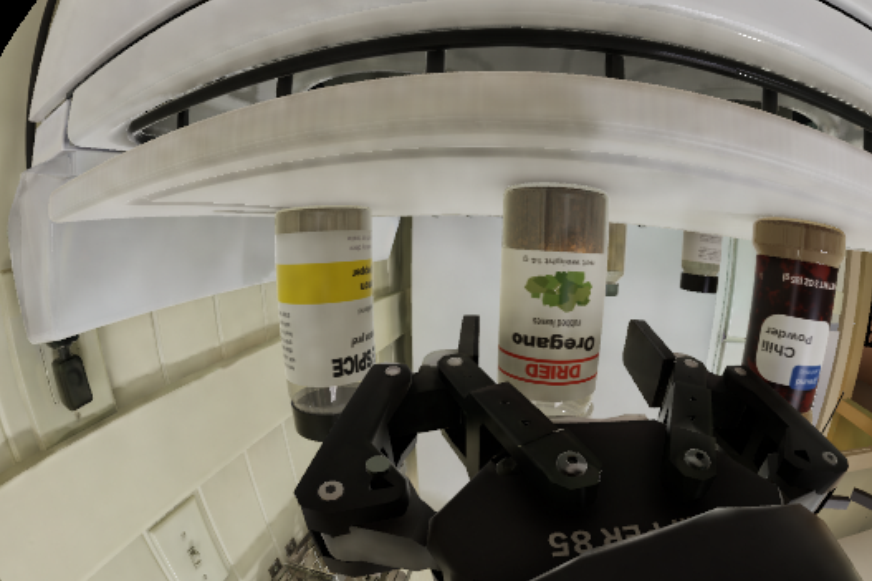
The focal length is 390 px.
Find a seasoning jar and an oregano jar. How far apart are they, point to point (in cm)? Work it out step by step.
Seasoning jar: at (306, 262), depth ≈ 20.8 cm
Oregano jar: at (541, 214), depth ≈ 12.9 cm
Gap in the image plane ≈ 12.5 cm
Depth gap = 20.8 - 12.9 = 7.9 cm
Straight-line distance = sqrt(gap in the image plane^2 + depth gap^2) = sqrt(12.5^2 + 7.9^2) = 14.8 cm
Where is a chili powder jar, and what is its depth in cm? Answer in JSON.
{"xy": [783, 363], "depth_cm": 13.4}
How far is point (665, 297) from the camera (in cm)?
70.6
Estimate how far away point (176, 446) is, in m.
0.26
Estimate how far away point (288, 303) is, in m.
0.22
